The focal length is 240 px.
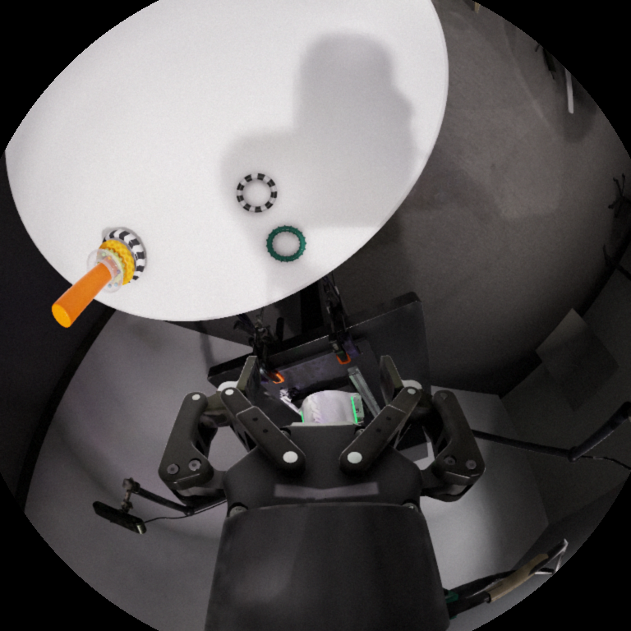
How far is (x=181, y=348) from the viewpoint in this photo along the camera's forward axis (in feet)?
5.59

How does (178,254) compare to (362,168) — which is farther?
(178,254)

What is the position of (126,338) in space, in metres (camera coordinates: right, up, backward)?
(-1.485, -0.178, -1.505)

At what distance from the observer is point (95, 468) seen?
77.4cm

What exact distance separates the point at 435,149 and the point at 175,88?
4.808 feet

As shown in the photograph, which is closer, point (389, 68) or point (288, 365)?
point (389, 68)

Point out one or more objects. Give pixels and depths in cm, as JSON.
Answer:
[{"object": "dark green ring", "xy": [297, 254], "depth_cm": 38.0}, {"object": "clear ring", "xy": [114, 287], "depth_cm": 30.1}, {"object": "yellow-orange ring", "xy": [121, 249], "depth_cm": 30.0}]

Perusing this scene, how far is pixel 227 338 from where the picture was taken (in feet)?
6.46

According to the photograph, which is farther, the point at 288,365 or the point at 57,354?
the point at 57,354

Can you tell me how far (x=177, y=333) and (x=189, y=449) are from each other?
2.02m

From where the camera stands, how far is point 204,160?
0.905 feet

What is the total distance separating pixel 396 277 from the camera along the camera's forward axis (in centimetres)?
169.3

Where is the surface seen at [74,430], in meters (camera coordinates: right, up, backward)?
(-1.482, -0.704, -0.835)

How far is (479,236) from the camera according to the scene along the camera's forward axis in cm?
148.1

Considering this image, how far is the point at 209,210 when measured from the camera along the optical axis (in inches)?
12.87

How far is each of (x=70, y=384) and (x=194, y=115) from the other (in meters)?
1.84

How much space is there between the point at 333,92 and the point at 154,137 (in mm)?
266

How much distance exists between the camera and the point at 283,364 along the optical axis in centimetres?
60.0
